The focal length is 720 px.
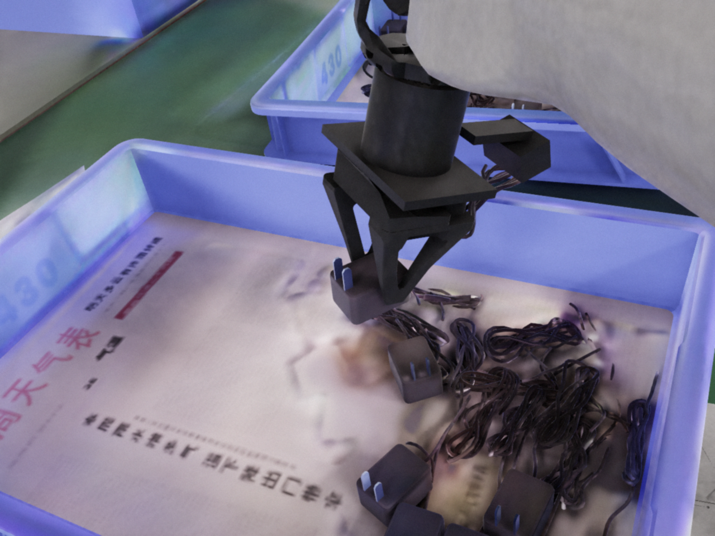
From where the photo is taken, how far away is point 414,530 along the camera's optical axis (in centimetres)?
47.0

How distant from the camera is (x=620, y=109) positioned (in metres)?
0.172

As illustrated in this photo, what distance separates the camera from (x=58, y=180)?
0.950 m

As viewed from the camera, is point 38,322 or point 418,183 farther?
point 38,322

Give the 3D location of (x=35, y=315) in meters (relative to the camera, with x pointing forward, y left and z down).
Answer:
(0.725, 0.326, 0.048)

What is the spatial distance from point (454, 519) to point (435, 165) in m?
0.251

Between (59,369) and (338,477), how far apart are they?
0.300 metres

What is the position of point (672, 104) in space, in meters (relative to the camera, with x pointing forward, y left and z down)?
(0.149, -0.066, -0.034)

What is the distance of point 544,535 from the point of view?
0.475m

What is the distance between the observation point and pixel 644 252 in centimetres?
60.6

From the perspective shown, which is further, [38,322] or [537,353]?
[38,322]

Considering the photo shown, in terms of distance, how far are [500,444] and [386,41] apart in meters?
0.301

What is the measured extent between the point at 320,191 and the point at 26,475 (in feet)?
1.202

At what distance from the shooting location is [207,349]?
2.172 ft

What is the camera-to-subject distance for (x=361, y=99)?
1.002m

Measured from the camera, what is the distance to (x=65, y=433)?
1.992ft

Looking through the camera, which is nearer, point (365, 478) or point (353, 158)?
point (353, 158)
